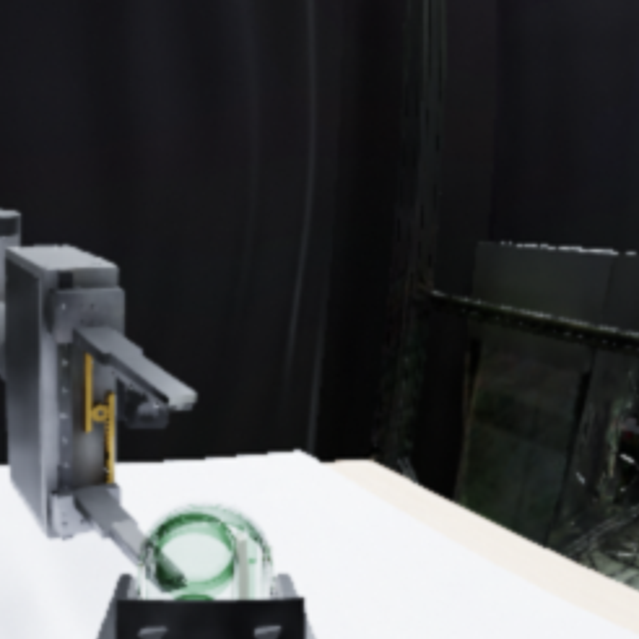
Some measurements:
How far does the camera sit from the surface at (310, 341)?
5.9 feet
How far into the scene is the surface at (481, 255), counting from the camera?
6.0 feet
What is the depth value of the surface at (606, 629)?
1.4 feet
